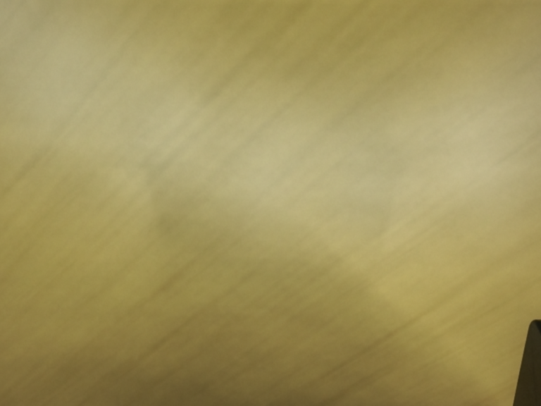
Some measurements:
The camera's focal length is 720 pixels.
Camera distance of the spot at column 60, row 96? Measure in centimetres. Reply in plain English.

Its depth is about 11.3 cm.

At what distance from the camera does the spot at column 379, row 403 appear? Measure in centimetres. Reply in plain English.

Depth: 15.3 cm.

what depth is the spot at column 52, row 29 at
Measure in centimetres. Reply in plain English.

Estimated at 10.6 cm.

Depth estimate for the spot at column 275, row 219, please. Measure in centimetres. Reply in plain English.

12.5 cm.

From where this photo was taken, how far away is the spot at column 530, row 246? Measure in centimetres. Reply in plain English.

12.4 cm or so.

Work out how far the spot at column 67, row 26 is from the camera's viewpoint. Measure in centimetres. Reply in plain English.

The spot at column 67, row 26 sits about 10.6 cm away.

